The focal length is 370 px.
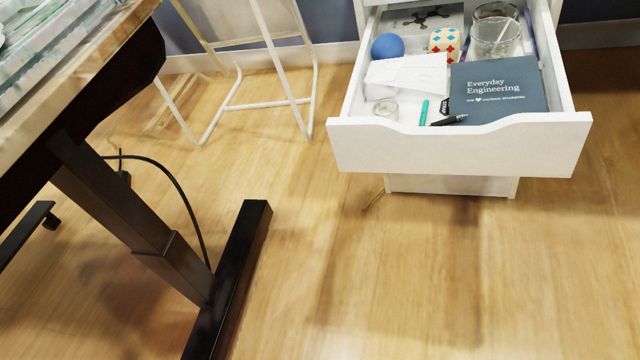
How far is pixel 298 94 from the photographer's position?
162.6cm

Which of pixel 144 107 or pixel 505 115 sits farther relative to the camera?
pixel 144 107

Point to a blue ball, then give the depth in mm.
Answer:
[387,40], 691 mm

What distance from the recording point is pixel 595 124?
115.7cm

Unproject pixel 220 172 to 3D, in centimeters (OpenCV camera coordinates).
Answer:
(-37.7, -3.0, 141.6)

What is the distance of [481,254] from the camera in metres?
0.973

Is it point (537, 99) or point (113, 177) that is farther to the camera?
point (113, 177)

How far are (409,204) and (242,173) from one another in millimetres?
617

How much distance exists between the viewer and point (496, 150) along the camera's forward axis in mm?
495

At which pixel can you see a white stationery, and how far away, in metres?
[428, 67], 0.663 metres

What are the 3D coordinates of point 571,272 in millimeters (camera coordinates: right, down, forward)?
(600, 220, 893)

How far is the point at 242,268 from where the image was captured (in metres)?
0.938

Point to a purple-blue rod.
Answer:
(531, 38)

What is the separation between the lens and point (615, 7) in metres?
1.276

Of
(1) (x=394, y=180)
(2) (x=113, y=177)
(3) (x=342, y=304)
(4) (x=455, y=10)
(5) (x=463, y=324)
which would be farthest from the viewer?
(1) (x=394, y=180)

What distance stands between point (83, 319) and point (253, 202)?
0.633 meters

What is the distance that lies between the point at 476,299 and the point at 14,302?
1428 mm

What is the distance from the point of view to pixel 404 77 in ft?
2.162

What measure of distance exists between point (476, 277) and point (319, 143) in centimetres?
71.2

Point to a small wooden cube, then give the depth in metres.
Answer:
[437, 42], 0.668 metres

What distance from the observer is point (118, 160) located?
5.311 feet
